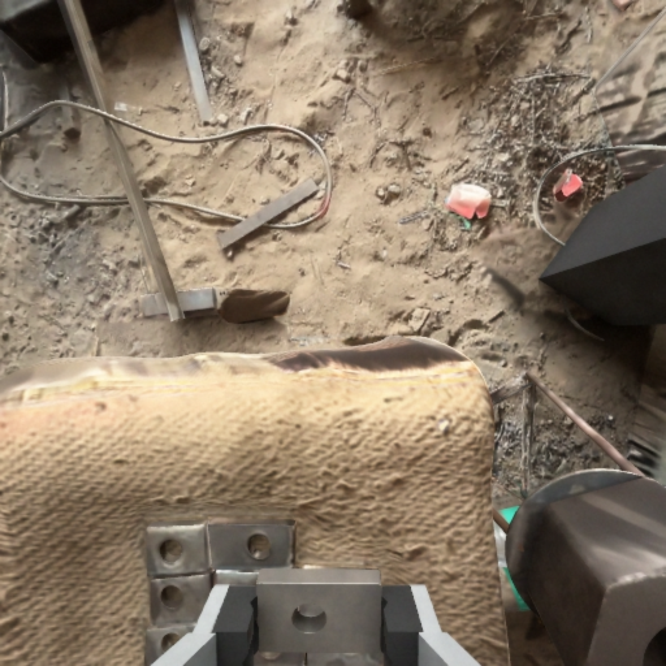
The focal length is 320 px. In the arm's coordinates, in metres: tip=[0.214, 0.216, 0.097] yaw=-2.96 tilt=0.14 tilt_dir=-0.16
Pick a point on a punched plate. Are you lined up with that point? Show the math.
Punched plate: at (225, 553)
Spot straight below the gripper: (339, 508)
Gap right in the picture ~ -0.057 m
Gap up in the picture ~ -0.025 m
Picture right, in the arm's axes = (cos(yaw), sin(yaw)) = (cos(-2.96), sin(-2.96)) = (-0.984, -0.181)
Picture up, in the arm's axes = (-sin(yaw), cos(yaw)) = (0.181, -0.984)
Move = gap right * picture right + gap up * picture up = -0.057 * (-0.984, -0.181) + (-0.025) * (0.181, -0.984) = (0.052, 0.035) m
New position = tip + move = (0.214, 0.216) + (0.052, 0.035) = (0.266, 0.251) m
Distance to move = sqrt(0.052**2 + 0.035**2) = 0.063 m
Lined up (within 0.02 m)? 0.063 >= 0.02, so no
